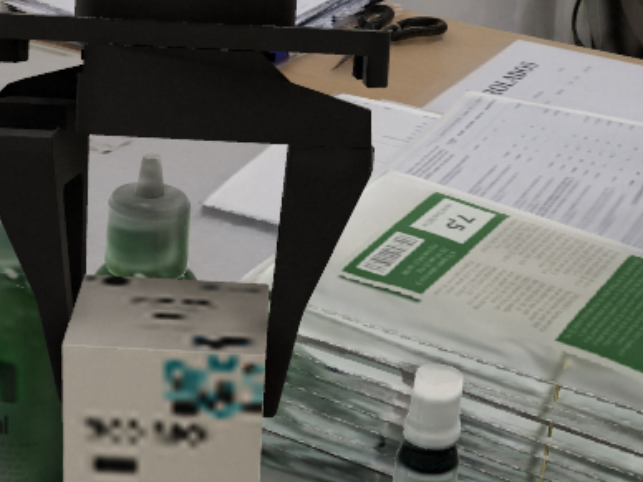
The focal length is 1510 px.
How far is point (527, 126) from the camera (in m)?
1.040
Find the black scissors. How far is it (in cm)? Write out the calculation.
Pixel: (398, 33)
Opposite edges: (358, 15), (437, 35)
Size in the image = sqrt((437 - 358)^2 + (35 - 15)^2) = 81 px
True size: about 7.9 cm
Distance from the camera = focal length * true size / size in the image = 1510 * 7.9 / 81 = 147.3 cm
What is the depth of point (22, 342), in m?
0.507
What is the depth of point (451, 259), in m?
0.667
